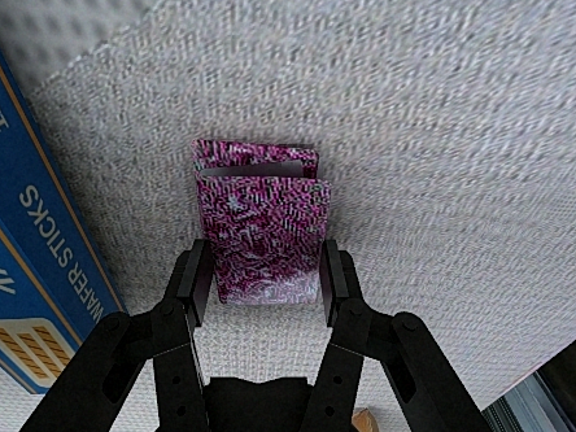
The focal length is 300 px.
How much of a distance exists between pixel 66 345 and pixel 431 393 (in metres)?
0.182

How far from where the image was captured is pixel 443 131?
0.450 ft

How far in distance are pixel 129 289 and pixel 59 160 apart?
0.094 metres

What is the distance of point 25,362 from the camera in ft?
0.563

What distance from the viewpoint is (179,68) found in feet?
0.386

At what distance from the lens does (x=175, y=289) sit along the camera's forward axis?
125mm

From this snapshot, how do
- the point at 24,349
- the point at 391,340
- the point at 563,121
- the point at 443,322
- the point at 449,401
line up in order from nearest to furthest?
1. the point at 449,401
2. the point at 391,340
3. the point at 563,121
4. the point at 24,349
5. the point at 443,322

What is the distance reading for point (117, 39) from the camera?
111 millimetres

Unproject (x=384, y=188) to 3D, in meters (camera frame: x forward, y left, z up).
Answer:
(0.154, -0.048, 0.014)

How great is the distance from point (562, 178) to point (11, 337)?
29.7cm

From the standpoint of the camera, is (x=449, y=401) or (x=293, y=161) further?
(x=293, y=161)

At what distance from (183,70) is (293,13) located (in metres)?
0.046

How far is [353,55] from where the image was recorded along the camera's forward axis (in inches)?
4.63

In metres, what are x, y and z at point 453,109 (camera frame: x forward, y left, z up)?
(0.132, -0.070, 0.045)

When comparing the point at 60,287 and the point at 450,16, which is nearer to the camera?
the point at 450,16

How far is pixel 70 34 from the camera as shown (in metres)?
0.110

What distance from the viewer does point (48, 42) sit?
11.1 centimetres
